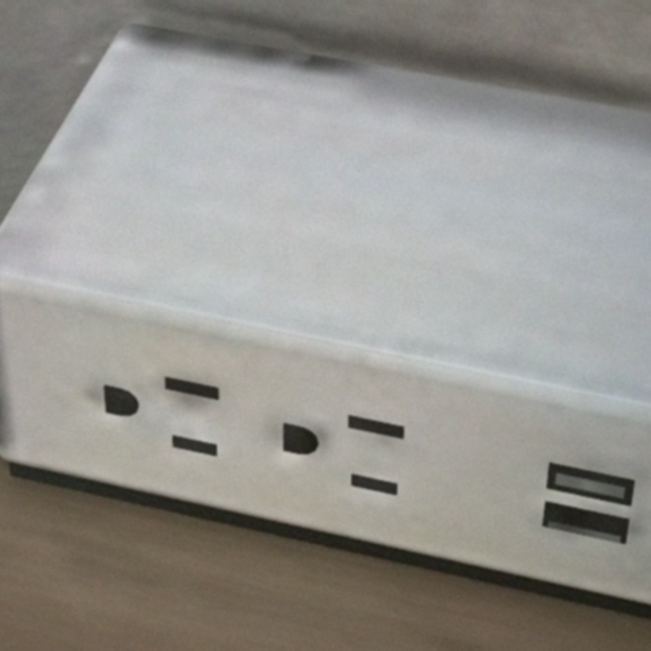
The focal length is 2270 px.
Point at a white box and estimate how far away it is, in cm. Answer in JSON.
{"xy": [370, 354], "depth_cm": 34.0}
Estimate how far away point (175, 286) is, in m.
0.35
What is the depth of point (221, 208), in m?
0.36
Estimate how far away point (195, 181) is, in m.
0.37
